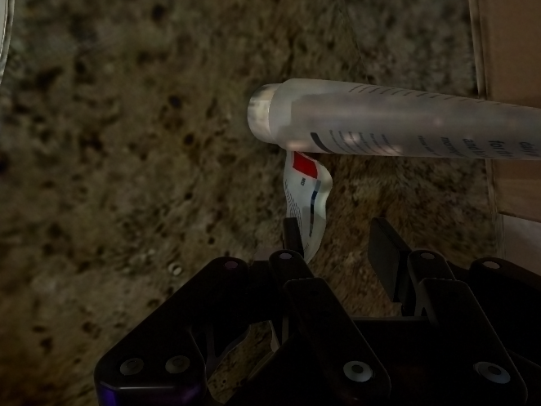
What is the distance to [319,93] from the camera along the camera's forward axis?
0.16m

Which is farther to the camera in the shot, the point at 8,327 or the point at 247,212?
the point at 247,212

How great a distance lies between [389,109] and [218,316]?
95mm

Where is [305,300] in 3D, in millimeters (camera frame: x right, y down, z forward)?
(9, 25, 92)

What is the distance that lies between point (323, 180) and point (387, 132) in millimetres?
57

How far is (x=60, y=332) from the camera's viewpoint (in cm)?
16.9

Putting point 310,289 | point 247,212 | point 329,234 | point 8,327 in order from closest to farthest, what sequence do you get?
point 310,289
point 8,327
point 247,212
point 329,234

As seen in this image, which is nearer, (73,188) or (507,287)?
(507,287)

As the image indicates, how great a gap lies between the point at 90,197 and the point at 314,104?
11.2cm

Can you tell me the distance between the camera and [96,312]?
0.18 meters

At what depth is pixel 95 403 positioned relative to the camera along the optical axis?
0.19 metres

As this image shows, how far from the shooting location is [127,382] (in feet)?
0.24

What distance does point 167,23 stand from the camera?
16.8cm

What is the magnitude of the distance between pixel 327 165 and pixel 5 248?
0.20m

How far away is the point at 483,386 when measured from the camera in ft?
0.22

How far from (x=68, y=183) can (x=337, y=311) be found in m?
0.13

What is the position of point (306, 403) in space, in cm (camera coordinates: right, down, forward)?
(0.7, 3.9, 7.0)

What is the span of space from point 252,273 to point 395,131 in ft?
0.24

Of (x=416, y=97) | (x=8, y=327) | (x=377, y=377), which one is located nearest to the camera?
(x=377, y=377)

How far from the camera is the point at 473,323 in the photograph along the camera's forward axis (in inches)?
3.32

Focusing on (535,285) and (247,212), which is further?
(247,212)

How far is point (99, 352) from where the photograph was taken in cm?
18.4

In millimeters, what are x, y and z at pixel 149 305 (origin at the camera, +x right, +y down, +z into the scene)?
(-67, 57, 197)
